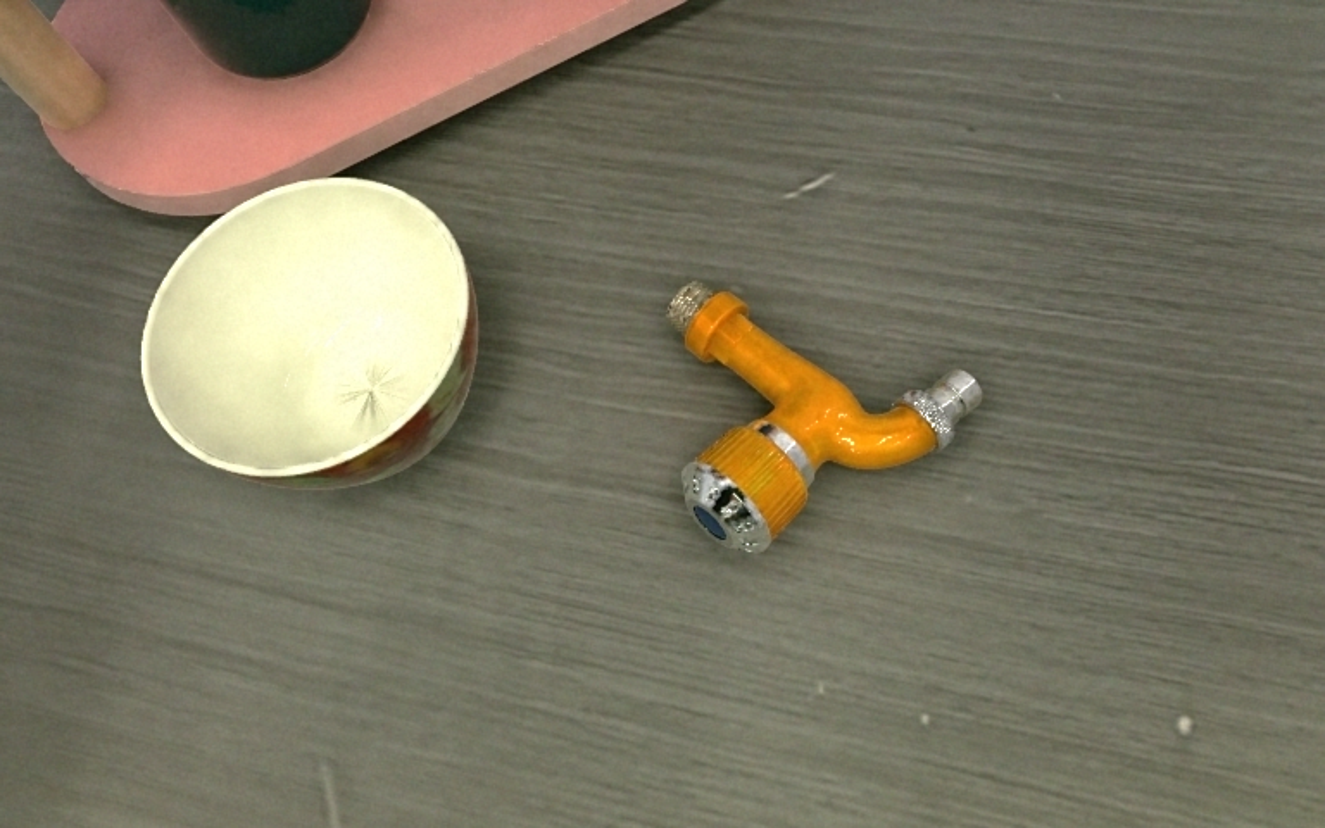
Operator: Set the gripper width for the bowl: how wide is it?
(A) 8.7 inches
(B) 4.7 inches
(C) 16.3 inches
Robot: B
